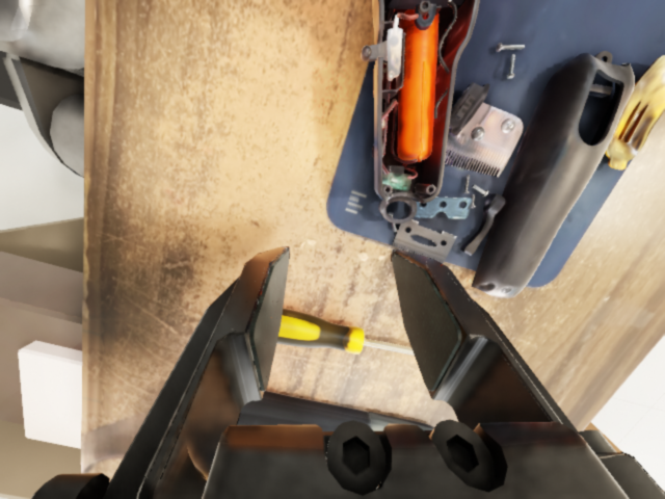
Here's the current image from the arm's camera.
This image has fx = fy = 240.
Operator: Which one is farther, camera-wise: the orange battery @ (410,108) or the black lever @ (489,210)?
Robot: The black lever
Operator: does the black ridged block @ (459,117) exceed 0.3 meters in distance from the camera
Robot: No
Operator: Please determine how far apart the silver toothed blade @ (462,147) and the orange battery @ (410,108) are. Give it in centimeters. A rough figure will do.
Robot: Roughly 5 centimeters
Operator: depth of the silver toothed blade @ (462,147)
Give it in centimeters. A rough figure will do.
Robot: Roughly 15 centimeters
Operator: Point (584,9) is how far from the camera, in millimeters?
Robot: Roughly 130 millimeters
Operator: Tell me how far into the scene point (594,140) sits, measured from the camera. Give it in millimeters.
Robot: Roughly 147 millimeters
